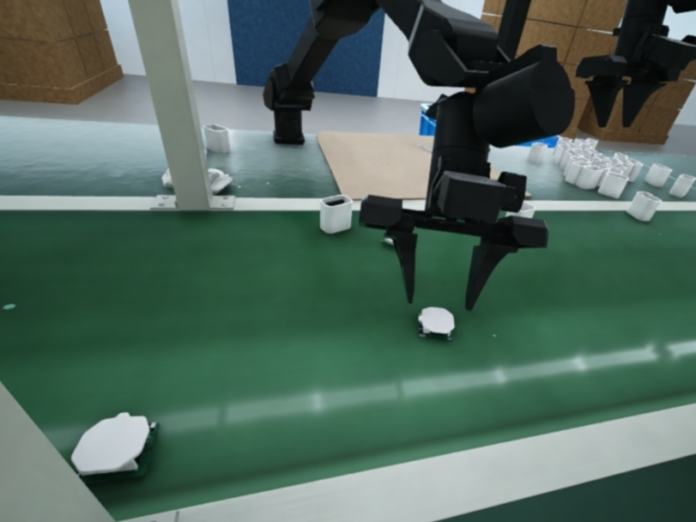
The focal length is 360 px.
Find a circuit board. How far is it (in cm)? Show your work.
Location: (432, 319)
Edge pixels: (418, 321), (453, 325)
Apparent size = √((453 - 418)² + (325 - 321)²) = 35 px
Real size ≈ 3.7 cm
Depth = focal length × real size / apparent size = 360 × 3.7 / 35 = 38.1 cm
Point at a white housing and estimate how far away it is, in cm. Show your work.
Location: (331, 207)
Edge pixels: (336, 195), (336, 231)
Apparent size = 231 - 195 = 36 px
Real size ≈ 5.1 cm
Depth = focal length × real size / apparent size = 360 × 5.1 / 36 = 51.0 cm
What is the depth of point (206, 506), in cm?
22.5
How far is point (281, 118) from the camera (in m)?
0.739
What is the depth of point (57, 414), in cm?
26.0
